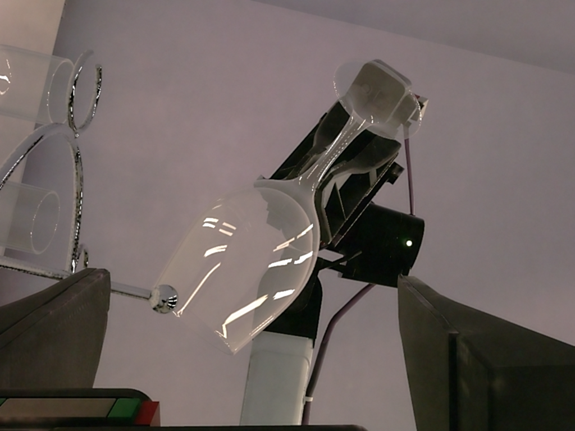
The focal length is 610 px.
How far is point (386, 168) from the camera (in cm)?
48.4
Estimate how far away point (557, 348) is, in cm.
11.9
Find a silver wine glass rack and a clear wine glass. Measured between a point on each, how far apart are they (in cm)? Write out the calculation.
Silver wine glass rack: pixel (34, 269), depth: about 30.6 cm
Clear wine glass: pixel (233, 254), depth: about 33.4 cm
Offset across the image: about 9.7 cm
Depth offset = 33.4 - 30.6 = 2.8 cm
Total distance = sqrt(offset across the image^2 + depth offset^2) = sqrt(9.7^2 + 2.8^2) = 10.1 cm
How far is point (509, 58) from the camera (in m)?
0.85
